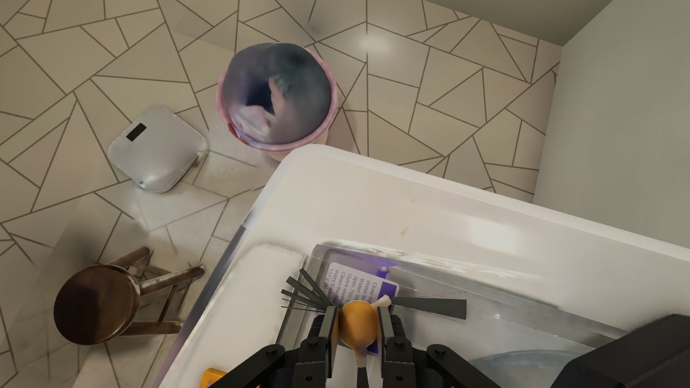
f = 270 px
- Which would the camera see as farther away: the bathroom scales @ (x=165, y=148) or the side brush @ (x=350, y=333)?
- the bathroom scales
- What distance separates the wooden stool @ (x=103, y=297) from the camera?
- 32.1 inches
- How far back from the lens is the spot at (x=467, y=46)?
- 51.0 inches
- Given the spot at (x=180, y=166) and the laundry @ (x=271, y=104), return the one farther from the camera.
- the spot at (x=180, y=166)
